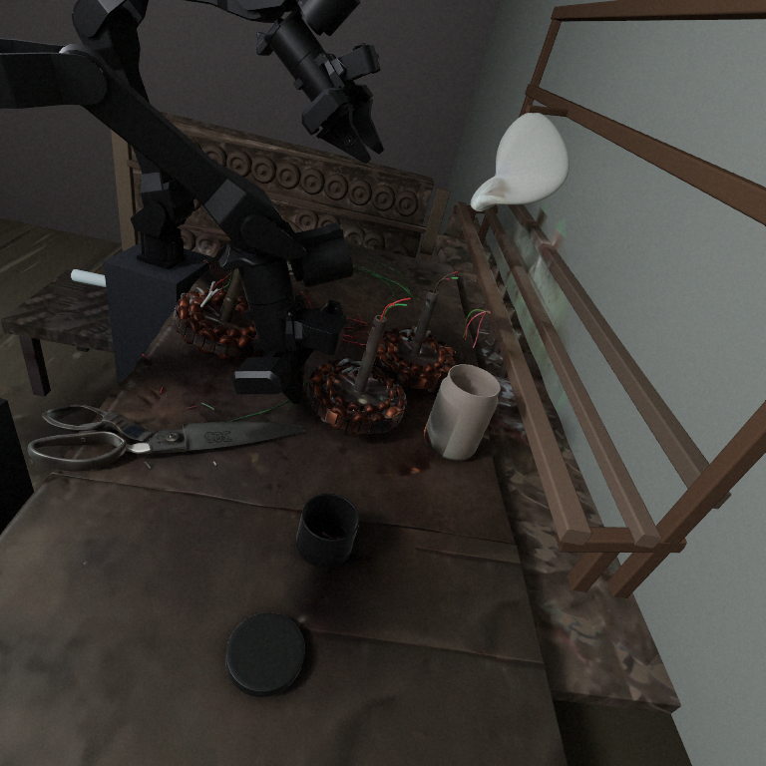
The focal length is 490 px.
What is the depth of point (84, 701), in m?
0.359
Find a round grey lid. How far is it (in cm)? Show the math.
Pixel: (259, 646)
Edges: (225, 654), (304, 654)
Size in the image = 304 - 225 = 79 px
Real size ≈ 6.3 cm
Depth = focal length × real size / size in the image = 490 × 6.3 / 79 = 39.1 cm
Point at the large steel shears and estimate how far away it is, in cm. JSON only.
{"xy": [210, 438], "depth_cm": 58.7}
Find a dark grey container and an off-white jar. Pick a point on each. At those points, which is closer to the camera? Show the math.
Dark grey container: pixel (335, 516), depth ≈ 52.8 cm
Off-white jar: pixel (453, 419), depth ≈ 62.2 cm
Depths: 52.8 < 62.2
Closer: dark grey container
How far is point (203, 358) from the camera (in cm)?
71.9
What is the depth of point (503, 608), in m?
0.499
